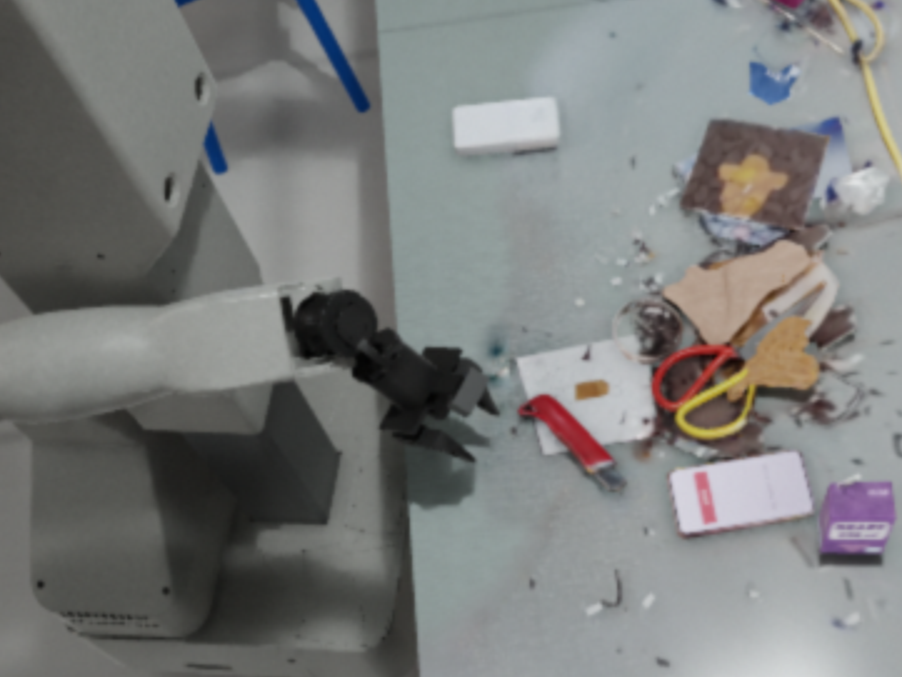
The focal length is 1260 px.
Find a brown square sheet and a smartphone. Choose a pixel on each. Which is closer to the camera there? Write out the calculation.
Brown square sheet: at (750, 181), depth ≈ 157.3 cm
Smartphone: at (740, 483), depth ≈ 138.6 cm
Compare the depths: 138.6 < 157.3
Answer: smartphone
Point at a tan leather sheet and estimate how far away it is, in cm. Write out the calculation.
Pixel: (738, 286)
Opposite edges: (691, 319), (781, 239)
Size in pixels = sqrt((781 - 691)^2 + (319 - 239)^2) = 120 px
True size ≈ 14.6 cm
Distance = focal length * true size / size in pixels = 1260 * 14.6 / 120 = 153.3 cm
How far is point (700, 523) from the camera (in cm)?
136.5
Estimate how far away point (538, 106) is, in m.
1.655
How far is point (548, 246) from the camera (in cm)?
157.1
